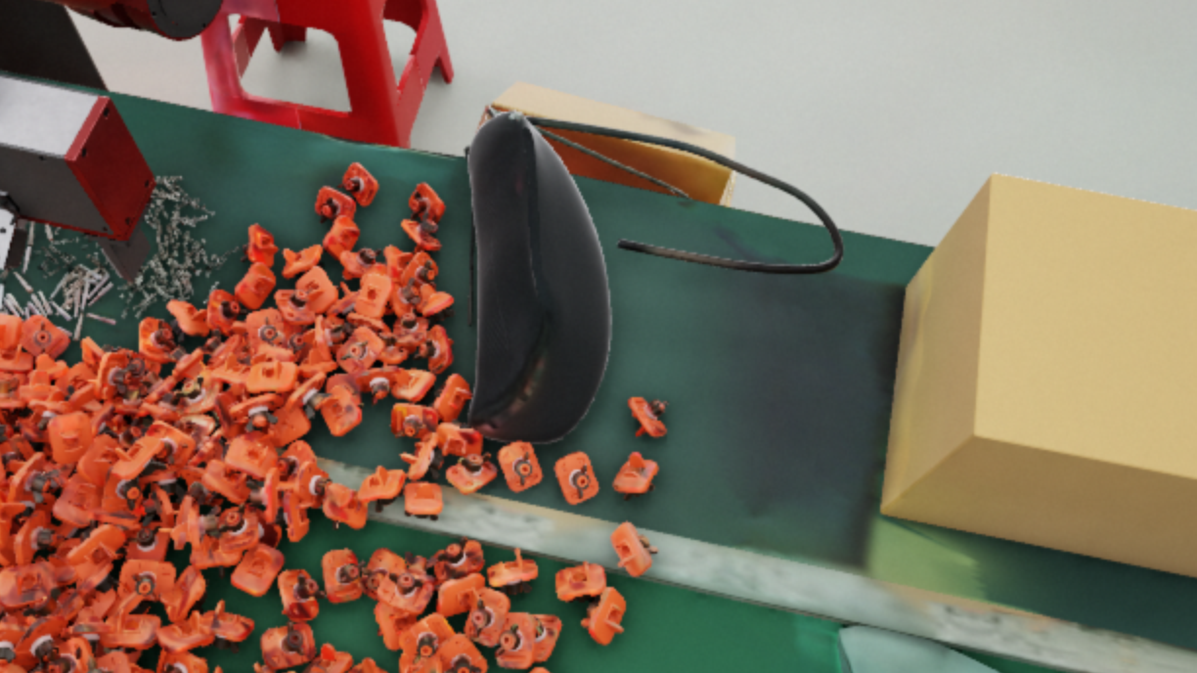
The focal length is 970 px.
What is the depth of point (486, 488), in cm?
74.1
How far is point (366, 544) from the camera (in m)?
0.726
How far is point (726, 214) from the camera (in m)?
0.880
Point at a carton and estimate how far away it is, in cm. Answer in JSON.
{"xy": [1176, 402], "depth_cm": 61.7}
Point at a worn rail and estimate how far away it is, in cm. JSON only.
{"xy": [1184, 664], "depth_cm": 70.1}
